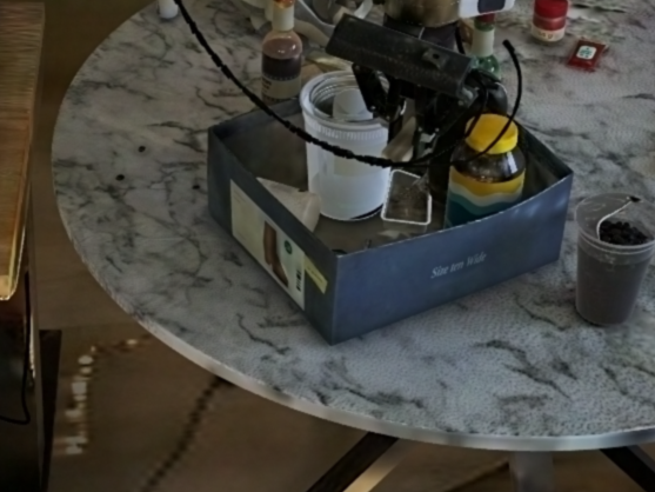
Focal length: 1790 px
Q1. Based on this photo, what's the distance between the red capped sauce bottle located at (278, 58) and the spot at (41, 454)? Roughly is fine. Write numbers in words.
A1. Seventy-five centimetres.

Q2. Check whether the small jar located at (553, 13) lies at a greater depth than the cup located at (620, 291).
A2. Yes.

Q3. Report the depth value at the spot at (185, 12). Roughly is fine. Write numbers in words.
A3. One hundred seventy-three centimetres.

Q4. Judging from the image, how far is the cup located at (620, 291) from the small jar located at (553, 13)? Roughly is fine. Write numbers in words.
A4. Fifty-seven centimetres.

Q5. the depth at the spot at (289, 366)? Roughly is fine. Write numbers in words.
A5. One hundred eighty-two centimetres.

